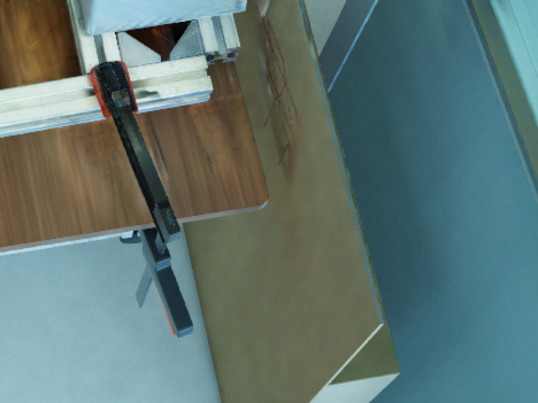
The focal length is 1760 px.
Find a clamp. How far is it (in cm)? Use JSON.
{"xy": [109, 78], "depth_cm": 177.0}
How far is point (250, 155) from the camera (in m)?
1.817
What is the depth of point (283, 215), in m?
1.908
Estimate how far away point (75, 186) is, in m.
1.794
